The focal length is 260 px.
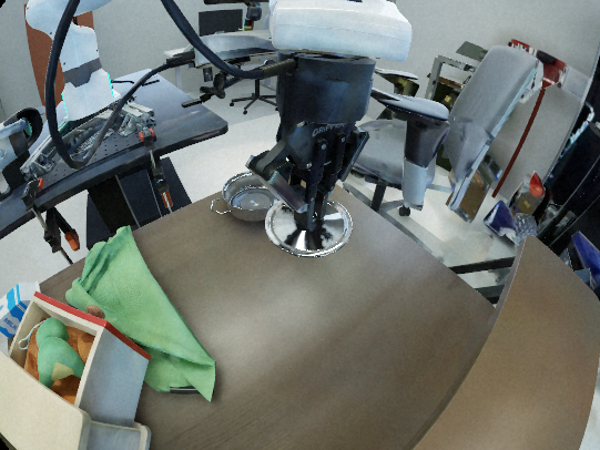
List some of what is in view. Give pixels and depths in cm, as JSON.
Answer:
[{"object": "silver pot lid", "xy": [292, 236], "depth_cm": 27.4}, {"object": "green cloth", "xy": [174, 341], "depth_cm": 22.5}, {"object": "green plush toy", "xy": [56, 362], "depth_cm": 11.3}, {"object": "grey office chair", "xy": [393, 141], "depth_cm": 101.0}]

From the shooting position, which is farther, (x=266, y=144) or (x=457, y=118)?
(x=266, y=144)

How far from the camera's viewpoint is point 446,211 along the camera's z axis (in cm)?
155.7

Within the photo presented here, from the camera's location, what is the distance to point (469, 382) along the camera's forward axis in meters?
0.112

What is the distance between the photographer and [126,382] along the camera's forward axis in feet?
0.548

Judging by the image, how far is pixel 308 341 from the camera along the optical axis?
25.6 centimetres

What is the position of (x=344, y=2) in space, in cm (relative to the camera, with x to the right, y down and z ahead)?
(2.0, -10.4, 8.8)

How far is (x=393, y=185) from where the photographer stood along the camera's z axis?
88.1cm

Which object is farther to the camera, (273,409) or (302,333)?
(302,333)

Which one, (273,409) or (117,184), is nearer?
(273,409)

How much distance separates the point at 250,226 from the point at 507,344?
338 mm

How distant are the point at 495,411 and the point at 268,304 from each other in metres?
0.246

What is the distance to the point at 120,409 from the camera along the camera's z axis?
0.483ft

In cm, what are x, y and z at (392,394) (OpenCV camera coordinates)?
(9.3, 17.4, 21.3)

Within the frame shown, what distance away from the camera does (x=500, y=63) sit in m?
0.580

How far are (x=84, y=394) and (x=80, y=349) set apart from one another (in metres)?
0.052

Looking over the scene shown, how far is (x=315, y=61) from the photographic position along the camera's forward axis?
0.139 m

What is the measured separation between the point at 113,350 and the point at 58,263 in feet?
5.206
